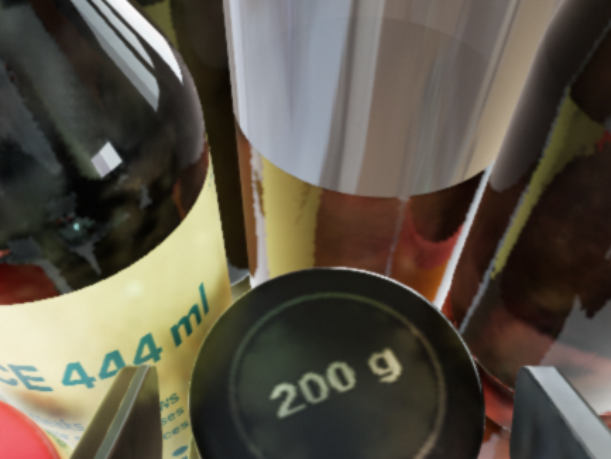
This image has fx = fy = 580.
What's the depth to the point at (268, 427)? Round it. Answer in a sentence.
In this image, the depth of the point at (268, 427) is roughly 11 centimeters.

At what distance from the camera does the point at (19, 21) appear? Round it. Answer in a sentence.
The z-distance from the camera to the point at (19, 21) is 8 centimeters.

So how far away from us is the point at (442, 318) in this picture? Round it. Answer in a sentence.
From the lens, the point at (442, 318) is about 12 centimeters away.

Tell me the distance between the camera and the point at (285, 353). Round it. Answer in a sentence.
The picture puts the point at (285, 353) at a depth of 12 centimeters.

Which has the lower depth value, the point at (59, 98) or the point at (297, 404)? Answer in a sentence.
In the comparison between the point at (59, 98) and the point at (297, 404), the closer to the camera is the point at (59, 98).

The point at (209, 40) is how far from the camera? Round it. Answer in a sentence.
The point at (209, 40) has a depth from the camera of 15 centimeters.

